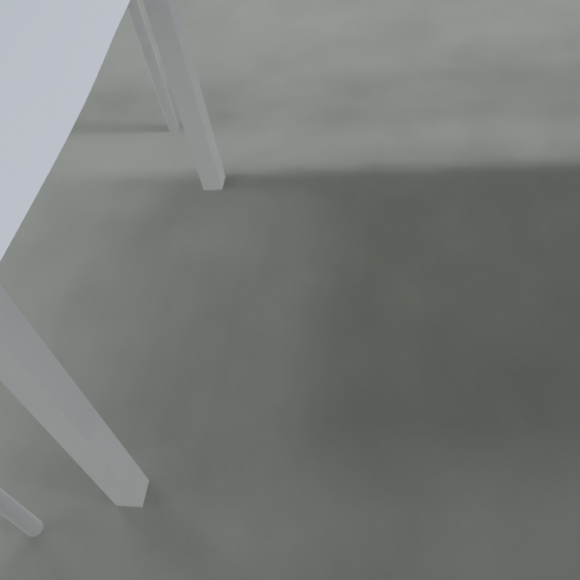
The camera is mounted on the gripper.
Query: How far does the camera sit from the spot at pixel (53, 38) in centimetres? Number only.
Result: 62.3
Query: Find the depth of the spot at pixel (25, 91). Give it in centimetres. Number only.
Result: 57.7
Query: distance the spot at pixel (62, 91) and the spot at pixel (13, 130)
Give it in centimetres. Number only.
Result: 9.9
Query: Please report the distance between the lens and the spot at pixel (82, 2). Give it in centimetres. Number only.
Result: 68.6
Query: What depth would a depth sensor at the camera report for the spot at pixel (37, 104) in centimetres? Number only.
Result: 59.5
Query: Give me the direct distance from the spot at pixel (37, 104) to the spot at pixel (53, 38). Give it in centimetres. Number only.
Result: 7.7
